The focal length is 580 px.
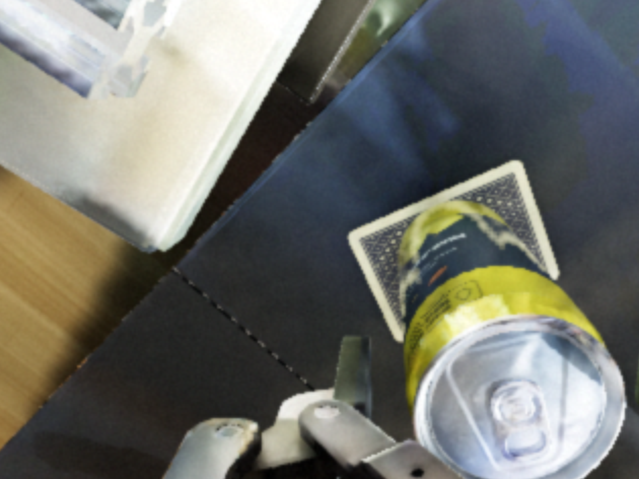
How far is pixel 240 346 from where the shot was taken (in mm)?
303

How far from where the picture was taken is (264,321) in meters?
0.298

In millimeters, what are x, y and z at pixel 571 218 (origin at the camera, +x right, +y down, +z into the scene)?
(122, -8, 266)

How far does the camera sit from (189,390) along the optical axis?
0.312 metres

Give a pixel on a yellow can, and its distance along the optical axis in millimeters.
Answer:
(512, 329), 133 millimeters

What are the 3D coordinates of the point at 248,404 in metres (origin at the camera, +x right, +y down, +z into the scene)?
(-0.036, 0.092, 0.311)

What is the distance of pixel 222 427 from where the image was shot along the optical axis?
111 mm

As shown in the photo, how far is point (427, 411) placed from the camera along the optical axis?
0.144 meters

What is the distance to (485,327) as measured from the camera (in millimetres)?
131

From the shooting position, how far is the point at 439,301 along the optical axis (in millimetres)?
158

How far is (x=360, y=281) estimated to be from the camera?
11.28 inches

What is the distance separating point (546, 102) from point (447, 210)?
0.221ft
